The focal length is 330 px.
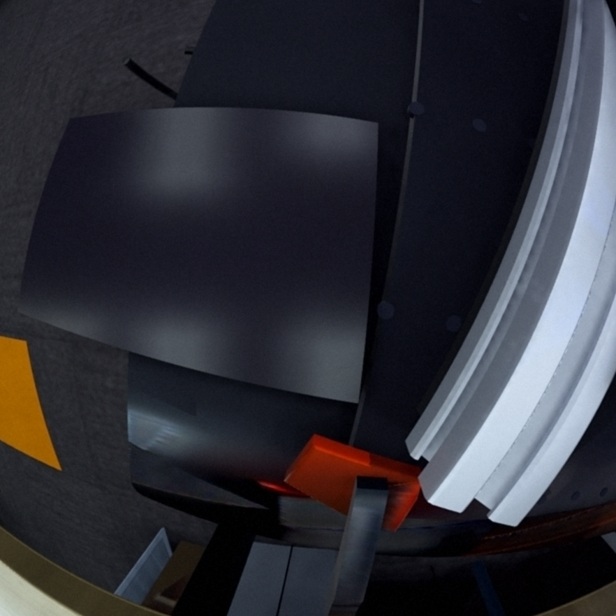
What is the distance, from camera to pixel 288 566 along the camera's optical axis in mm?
821

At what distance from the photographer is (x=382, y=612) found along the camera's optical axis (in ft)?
3.097

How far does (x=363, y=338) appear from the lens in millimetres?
110

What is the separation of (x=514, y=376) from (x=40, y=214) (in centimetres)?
20.1

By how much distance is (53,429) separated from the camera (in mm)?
999

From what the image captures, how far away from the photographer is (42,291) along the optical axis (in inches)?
4.88

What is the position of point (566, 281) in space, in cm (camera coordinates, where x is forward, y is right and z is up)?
(6.3, 6.4, 0.6)

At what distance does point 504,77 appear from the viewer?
0.098 m

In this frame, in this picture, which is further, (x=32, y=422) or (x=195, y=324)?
(x=32, y=422)

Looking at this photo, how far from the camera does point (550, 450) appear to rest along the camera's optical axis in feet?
0.222

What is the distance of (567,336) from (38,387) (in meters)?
1.510

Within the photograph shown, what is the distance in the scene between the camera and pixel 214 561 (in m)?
0.433

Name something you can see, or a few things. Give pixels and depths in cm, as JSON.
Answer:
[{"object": "black rectangular slab", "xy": [225, 279], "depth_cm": 11.3}]

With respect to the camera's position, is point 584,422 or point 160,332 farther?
point 160,332

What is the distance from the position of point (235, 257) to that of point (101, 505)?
150.4 centimetres

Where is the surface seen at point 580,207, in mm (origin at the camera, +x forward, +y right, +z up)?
(61, 70, 25)

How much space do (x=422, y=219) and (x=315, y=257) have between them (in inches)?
1.63
